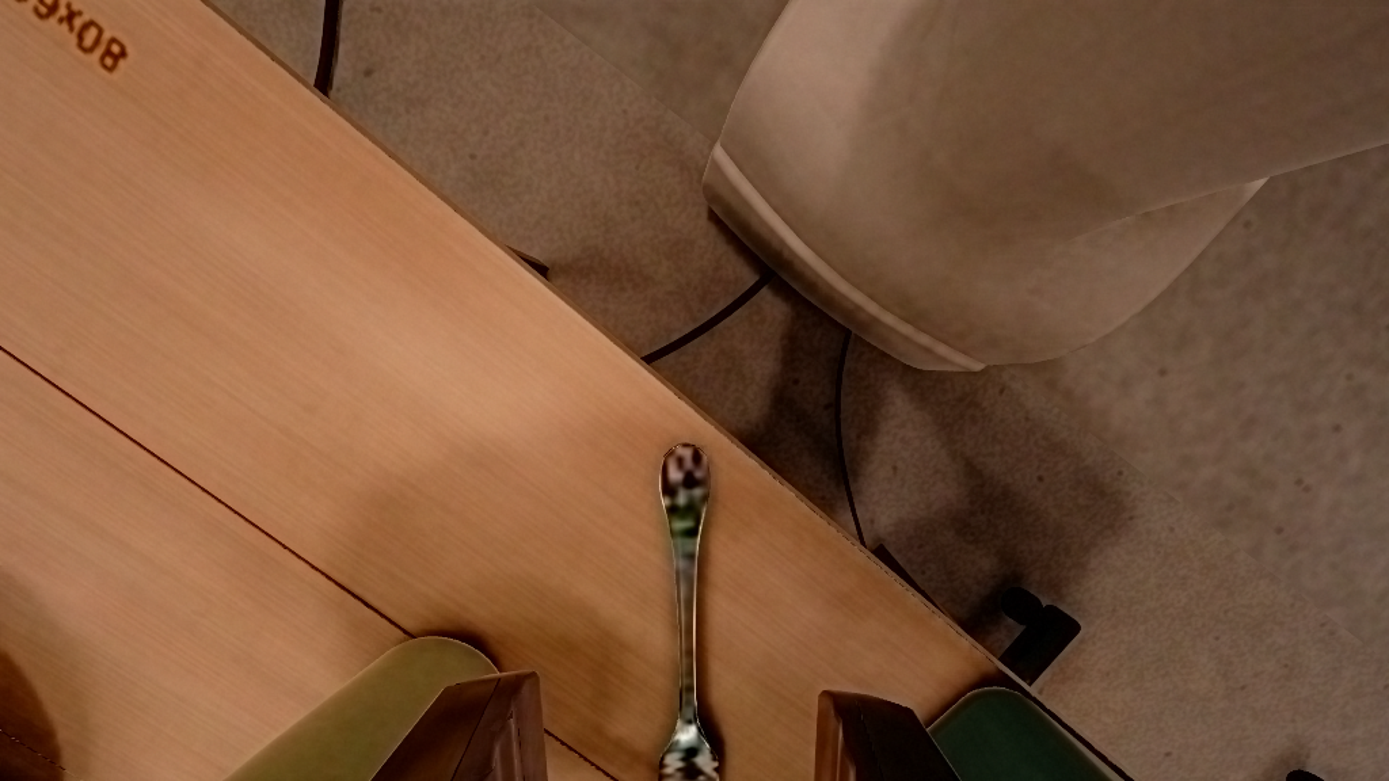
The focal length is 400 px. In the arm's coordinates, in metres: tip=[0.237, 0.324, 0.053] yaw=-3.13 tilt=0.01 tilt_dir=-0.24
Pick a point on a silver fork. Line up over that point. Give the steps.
Silver fork: at (682, 490)
Spot straight below the gripper: (688, 537)
Error right in the image ~ -0.003 m
Error up in the image ~ 0.018 m
Image right, in the arm's axes = (cos(yaw), sin(yaw)) = (cos(-3.13), sin(-3.13)) = (-1.000, -0.012)
Image up, in the arm's axes = (-sin(yaw), cos(yaw)) = (0.012, -1.000)
Move = error right * image right + error up * image up = -0.003 * (-1.000, -0.012) + 0.018 * (0.012, -1.000) = (0.003, -0.018) m
New position = tip + move = (0.237, 0.324) + (0.003, -0.018) = (0.240, 0.306) m
Length of the move = sqrt(0.003**2 + (-0.018)**2) = 0.018 m
Lined up before moving (within 0.02 m)? 0.018 < 0.02, so yes
